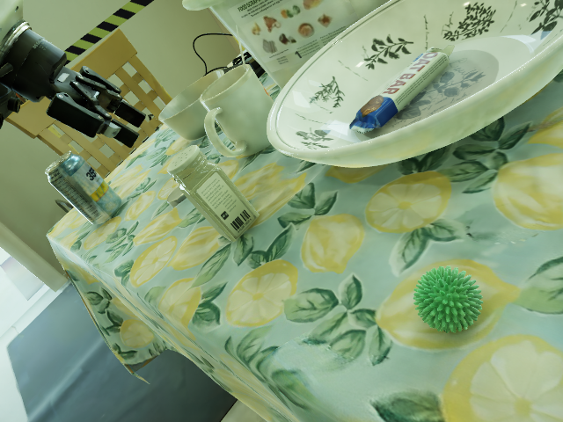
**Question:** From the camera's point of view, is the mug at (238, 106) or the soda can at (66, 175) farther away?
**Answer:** soda can

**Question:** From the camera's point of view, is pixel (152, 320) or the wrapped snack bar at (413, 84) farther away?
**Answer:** pixel (152, 320)

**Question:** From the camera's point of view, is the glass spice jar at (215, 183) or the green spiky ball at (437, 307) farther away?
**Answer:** glass spice jar

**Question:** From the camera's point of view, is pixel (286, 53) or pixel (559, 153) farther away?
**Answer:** pixel (286, 53)

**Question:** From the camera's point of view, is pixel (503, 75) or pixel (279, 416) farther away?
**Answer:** pixel (279, 416)

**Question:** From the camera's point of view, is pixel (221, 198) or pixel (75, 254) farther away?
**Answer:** pixel (75, 254)

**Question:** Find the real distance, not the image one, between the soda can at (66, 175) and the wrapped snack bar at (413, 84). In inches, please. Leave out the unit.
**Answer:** 21.7

